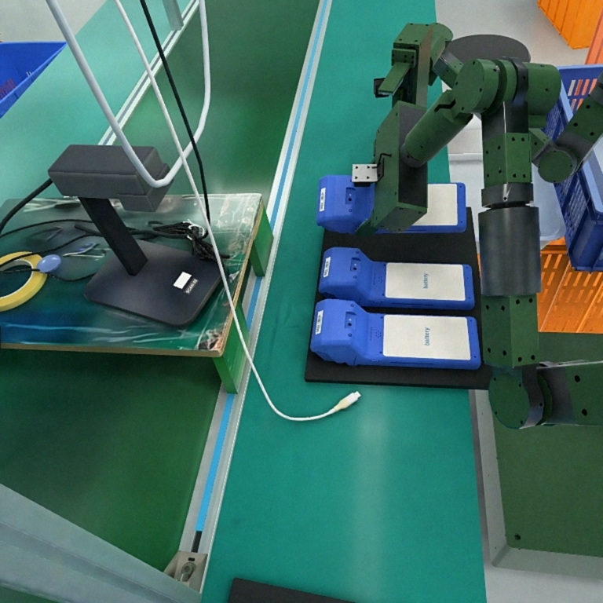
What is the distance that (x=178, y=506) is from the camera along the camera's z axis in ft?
1.993

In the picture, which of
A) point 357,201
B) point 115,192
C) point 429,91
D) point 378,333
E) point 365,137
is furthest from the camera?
point 429,91

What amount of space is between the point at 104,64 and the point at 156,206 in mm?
1162

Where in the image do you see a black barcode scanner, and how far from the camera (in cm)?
(137, 286), 66.2 cm

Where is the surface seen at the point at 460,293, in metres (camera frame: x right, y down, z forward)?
(0.232, -0.012, 0.715)

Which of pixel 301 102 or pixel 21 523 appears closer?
pixel 21 523

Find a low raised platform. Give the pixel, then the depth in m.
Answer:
(66, 308), 0.686 m

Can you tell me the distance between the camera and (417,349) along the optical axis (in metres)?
0.665

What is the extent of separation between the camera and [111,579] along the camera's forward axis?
36.8cm

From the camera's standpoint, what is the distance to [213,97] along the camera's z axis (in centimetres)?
123.3

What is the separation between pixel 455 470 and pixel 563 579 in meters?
0.795

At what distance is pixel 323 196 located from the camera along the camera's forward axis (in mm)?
751

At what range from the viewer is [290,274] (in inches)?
32.19

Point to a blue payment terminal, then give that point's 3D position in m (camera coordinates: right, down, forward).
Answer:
[406, 341], at (0.144, 0.055, 0.674)

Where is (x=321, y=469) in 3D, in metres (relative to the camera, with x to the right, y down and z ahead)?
(0.025, 0.207, 0.608)

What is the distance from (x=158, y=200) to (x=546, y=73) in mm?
422

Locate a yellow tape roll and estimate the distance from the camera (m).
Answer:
[49, 267], 0.722 m

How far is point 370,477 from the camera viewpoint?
593 mm

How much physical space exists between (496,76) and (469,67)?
0.101 ft

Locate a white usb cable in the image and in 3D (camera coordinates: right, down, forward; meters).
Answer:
[347,402], at (0.061, 0.134, 0.650)

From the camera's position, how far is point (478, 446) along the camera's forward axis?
1.326 meters

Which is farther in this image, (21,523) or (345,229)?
(345,229)
